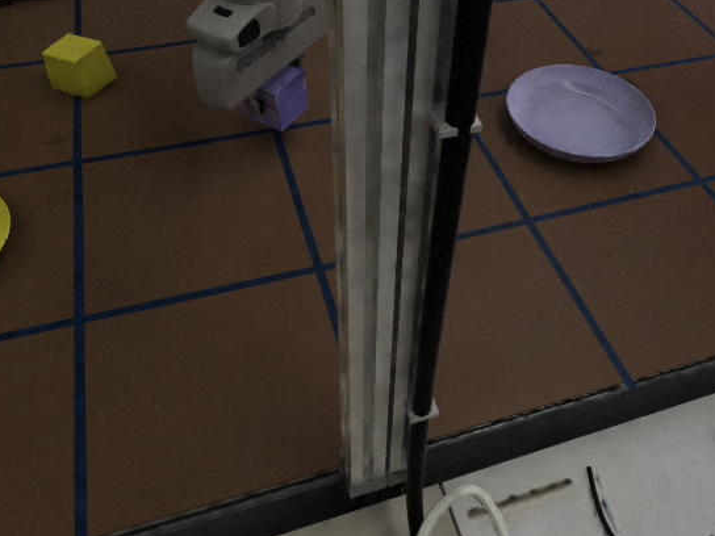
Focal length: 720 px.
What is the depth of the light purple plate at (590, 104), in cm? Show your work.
Actual size ≈ 20.2 cm
Opposite edges: (507, 95), (653, 132)
Size in the image = √((653 - 507)² + (132 - 95)²) = 151 px
Depth = focal length × actual size / size in the image = 720 × 20.2 / 151 = 96.3 cm
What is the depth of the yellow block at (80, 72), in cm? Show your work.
Actual size ≈ 8.2 cm
Opposite edges: (59, 40), (95, 93)
Size in the image = √((95 - 59)² + (93 - 40)²) = 64 px
Depth = focal length × actual size / size in the image = 720 × 8.2 / 64 = 92.2 cm
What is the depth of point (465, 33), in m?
0.304
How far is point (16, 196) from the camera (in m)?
0.839
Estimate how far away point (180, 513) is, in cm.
59.8
